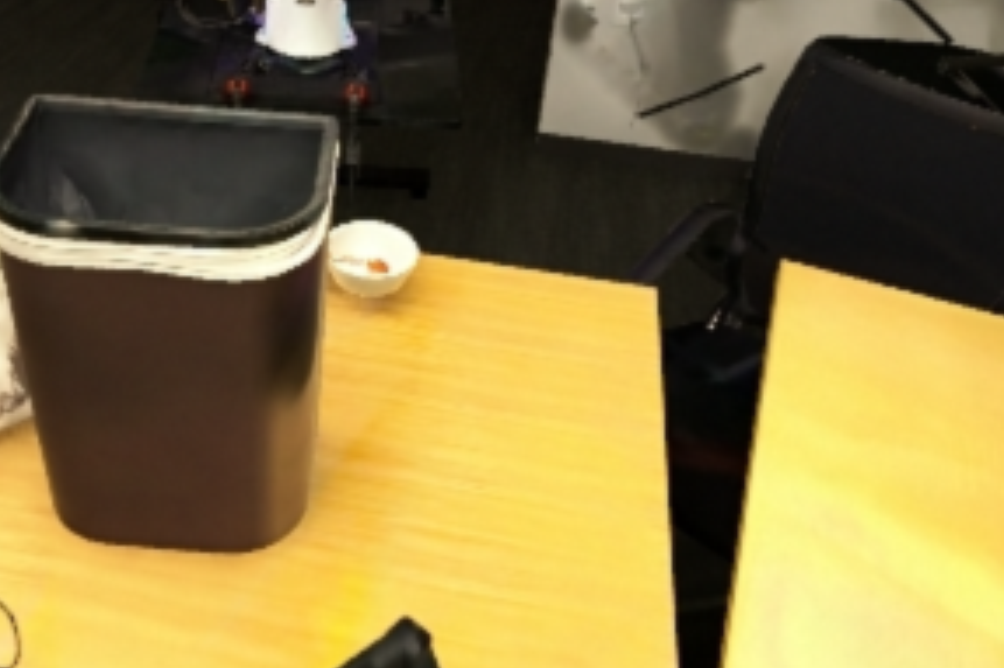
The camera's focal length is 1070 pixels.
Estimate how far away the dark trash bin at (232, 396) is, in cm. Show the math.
Actual span ≈ 27.7 cm
Edge pixels: (31, 409), (320, 376)
Span in pixels = √((320 - 31)² + (409 - 376)²) = 291 px
Depth = focal length × actual span / span in pixels = 1070 × 27.7 / 291 = 101.9 cm
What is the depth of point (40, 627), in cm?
103.0
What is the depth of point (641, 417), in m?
1.311
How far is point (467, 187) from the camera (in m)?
3.116
